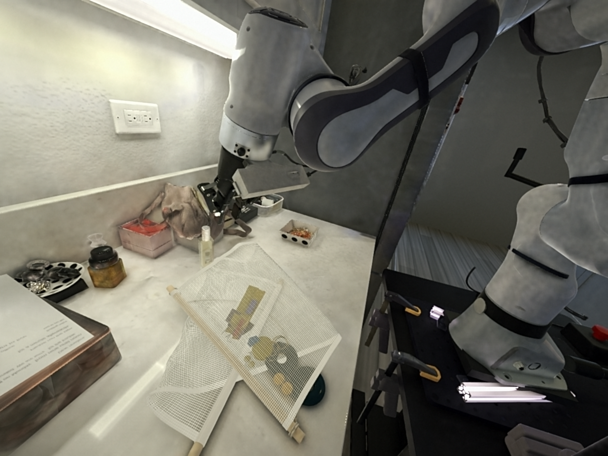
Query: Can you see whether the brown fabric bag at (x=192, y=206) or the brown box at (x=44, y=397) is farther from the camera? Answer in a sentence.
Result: Depth comparison of the brown fabric bag at (x=192, y=206) and the brown box at (x=44, y=397): the farther is the brown fabric bag.
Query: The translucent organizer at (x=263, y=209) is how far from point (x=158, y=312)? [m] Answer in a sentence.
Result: A straight line from point (x=158, y=312) to the translucent organizer at (x=263, y=209) would be 0.488 meters long.
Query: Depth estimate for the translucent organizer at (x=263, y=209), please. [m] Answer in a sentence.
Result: The translucent organizer at (x=263, y=209) sits 0.828 meters from the camera.
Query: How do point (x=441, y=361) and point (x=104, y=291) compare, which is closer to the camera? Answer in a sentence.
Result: From the camera's viewpoint, the closer of point (x=441, y=361) and point (x=104, y=291) is point (x=104, y=291).
